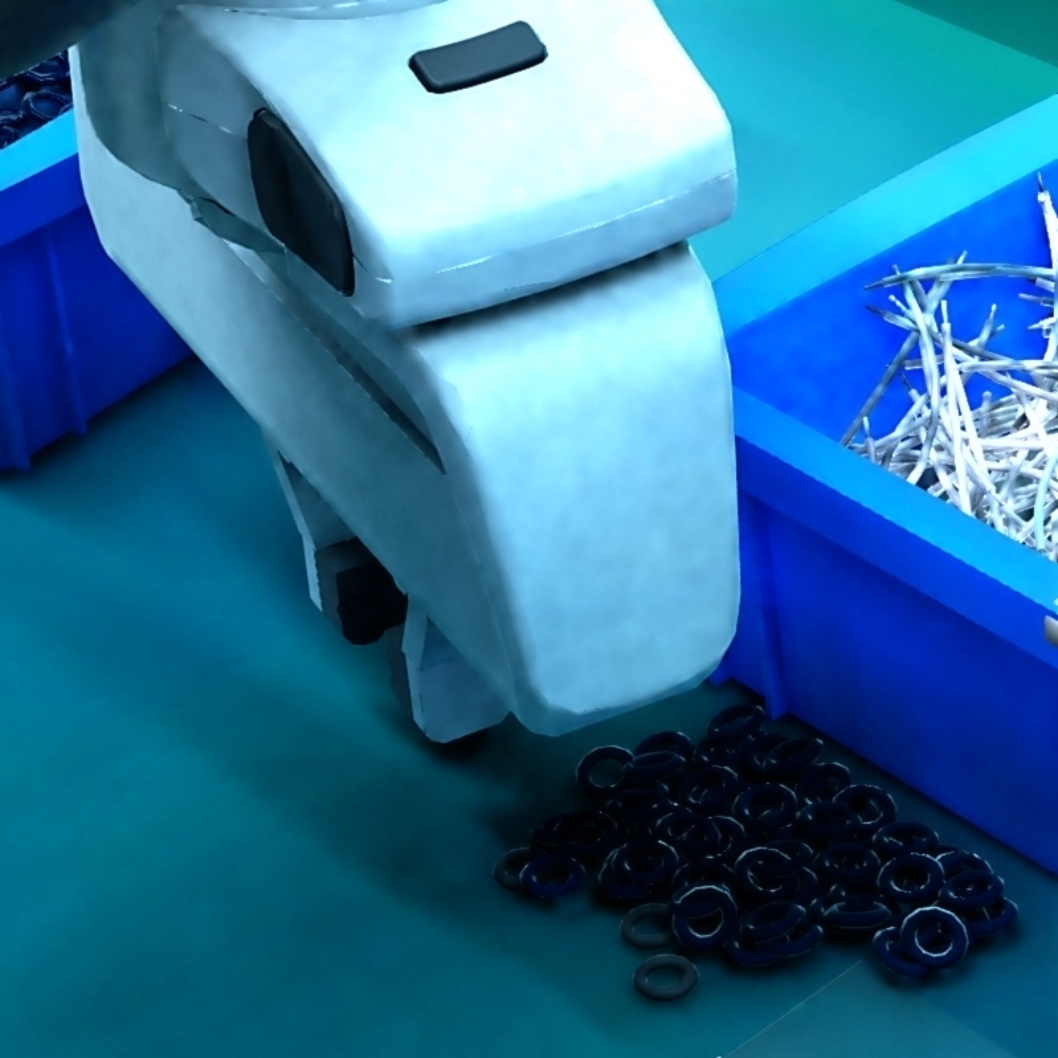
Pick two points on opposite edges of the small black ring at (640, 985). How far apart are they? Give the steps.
Actual span ~ 1.1 cm
Opposite edges: (633, 978), (699, 978)
Span in pixels = 699 - 633 = 66 px
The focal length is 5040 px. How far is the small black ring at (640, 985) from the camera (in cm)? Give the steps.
Depth = focal length * actual span / span in pixels = 5040 * 1.1 / 66 = 84.0 cm
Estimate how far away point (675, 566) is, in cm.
80.3
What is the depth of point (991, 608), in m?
0.837
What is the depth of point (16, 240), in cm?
100.2
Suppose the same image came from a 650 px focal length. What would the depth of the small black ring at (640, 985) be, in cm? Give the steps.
Depth = focal length * actual span / span in pixels = 650 * 1.1 / 66 = 10.8 cm
